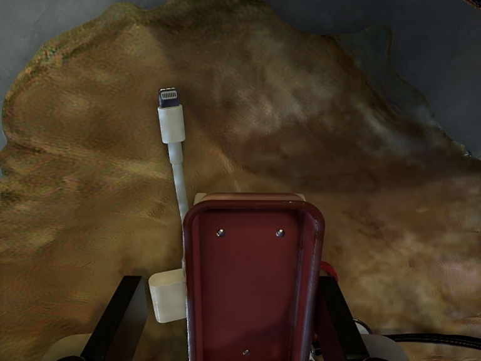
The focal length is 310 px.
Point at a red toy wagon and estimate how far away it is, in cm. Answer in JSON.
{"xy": [261, 247], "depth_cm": 12.9}
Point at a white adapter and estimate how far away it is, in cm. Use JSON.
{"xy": [174, 130], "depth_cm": 11.2}
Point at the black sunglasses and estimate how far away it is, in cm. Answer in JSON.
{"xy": [454, 340], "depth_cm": 15.4}
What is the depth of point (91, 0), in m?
0.132
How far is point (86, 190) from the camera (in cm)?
12.3
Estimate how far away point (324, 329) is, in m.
0.108
